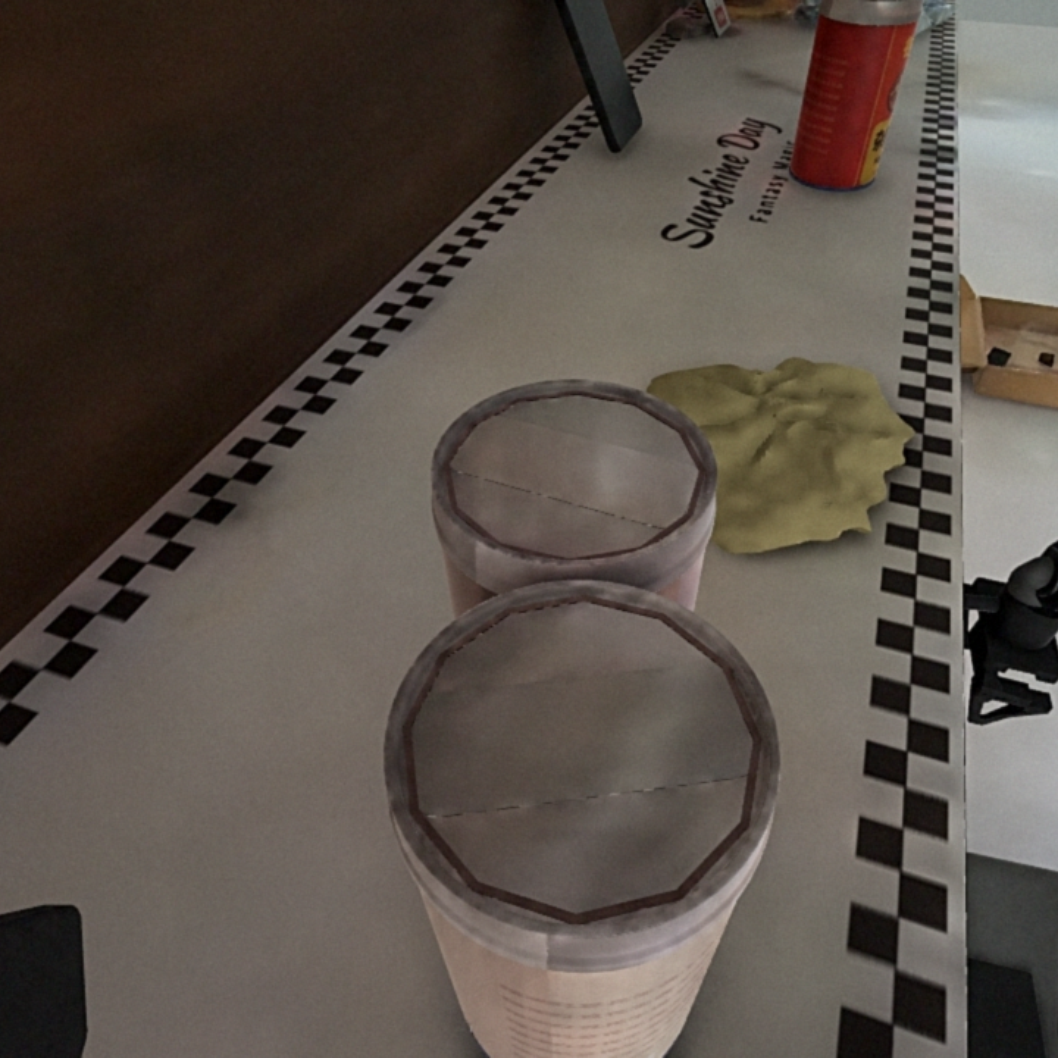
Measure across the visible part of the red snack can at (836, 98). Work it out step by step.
Real span ~ 6.3 cm
Opposite edges: (804, 92), (893, 110)
Apparent span = sqrt((893 - 804)**2 + (110 - 92)**2) = 91 px
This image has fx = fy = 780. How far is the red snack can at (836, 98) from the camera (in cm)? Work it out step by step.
Depth = focal length * real span / apparent span = 780 * 6.3 / 91 = 54.0 cm
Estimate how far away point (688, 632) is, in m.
0.144
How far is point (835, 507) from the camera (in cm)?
32.5
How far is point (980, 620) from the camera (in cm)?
72.4
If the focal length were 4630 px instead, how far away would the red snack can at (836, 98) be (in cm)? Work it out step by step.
Depth = focal length * real span / apparent span = 4630 * 6.3 / 91 = 320.5 cm
